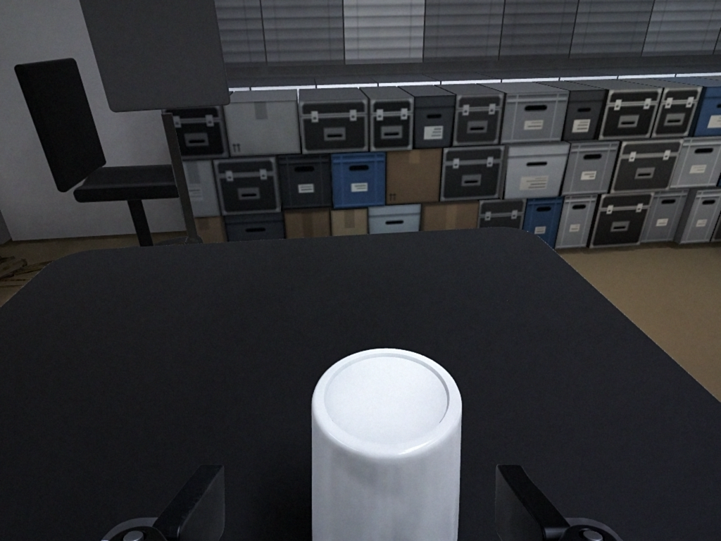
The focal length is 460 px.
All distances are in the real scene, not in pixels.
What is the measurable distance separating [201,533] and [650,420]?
36.5 centimetres

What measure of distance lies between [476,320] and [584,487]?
20.4cm

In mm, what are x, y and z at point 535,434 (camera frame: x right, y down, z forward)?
(134, 125, 352)

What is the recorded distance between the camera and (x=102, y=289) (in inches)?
22.10

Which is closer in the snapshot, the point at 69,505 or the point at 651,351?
the point at 69,505

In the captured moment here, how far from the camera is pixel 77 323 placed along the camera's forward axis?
49.7cm

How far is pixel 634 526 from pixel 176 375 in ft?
1.21

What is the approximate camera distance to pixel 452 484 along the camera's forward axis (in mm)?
212

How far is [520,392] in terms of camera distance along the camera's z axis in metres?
0.39

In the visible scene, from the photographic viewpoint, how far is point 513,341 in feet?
1.50

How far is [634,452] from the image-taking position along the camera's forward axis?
336 mm

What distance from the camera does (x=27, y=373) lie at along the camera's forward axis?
0.43m

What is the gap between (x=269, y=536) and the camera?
0.936 feet

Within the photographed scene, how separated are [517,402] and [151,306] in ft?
1.32

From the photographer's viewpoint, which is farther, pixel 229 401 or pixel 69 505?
pixel 229 401

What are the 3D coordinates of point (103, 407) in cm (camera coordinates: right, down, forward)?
(-21.5, 11.5, 38.6)

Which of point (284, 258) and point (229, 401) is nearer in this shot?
point (229, 401)
